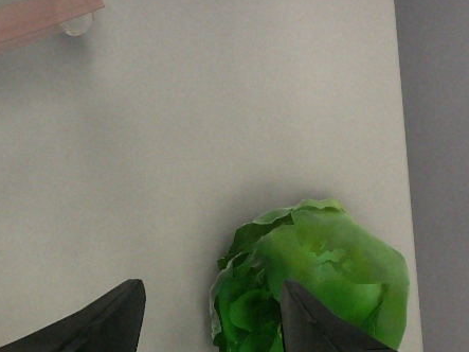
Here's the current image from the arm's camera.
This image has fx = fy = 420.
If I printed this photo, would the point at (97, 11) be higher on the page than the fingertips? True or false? True.
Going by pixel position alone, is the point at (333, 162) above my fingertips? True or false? True.
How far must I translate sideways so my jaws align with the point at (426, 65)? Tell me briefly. Estimate: 169 millimeters right.
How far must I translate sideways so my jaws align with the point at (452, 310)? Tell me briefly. Estimate: 214 millimeters right.
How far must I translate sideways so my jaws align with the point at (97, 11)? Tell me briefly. Estimate: 70 millimeters left.
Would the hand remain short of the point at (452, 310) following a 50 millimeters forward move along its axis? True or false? true
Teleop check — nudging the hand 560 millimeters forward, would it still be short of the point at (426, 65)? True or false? false
